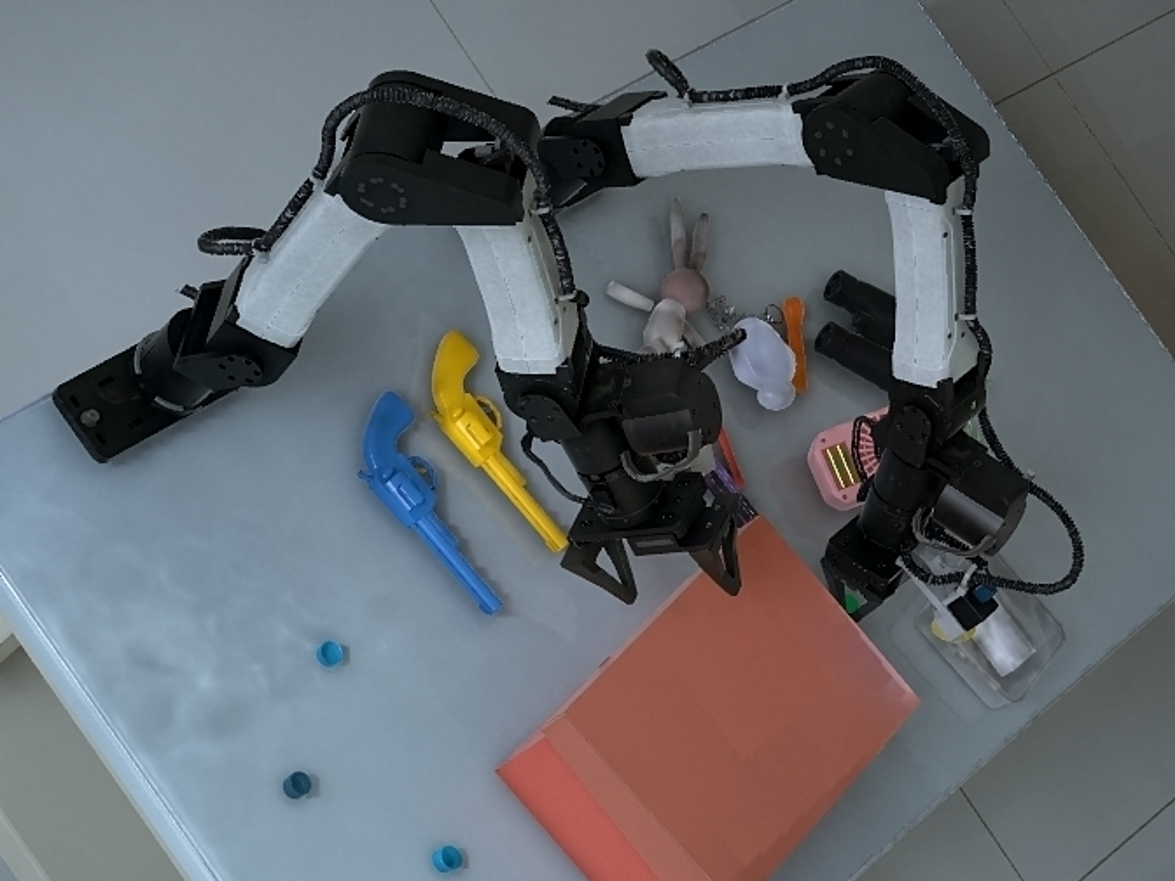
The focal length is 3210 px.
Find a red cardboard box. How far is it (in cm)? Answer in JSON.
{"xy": [707, 708], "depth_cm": 257.5}
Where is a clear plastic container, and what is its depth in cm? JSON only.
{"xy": [964, 668], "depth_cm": 290.7}
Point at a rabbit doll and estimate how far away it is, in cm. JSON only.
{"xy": [682, 294], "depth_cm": 287.5}
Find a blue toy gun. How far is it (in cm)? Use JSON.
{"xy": [399, 478], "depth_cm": 261.1}
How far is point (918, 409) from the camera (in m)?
2.655
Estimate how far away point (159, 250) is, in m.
3.132
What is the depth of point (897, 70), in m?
2.526
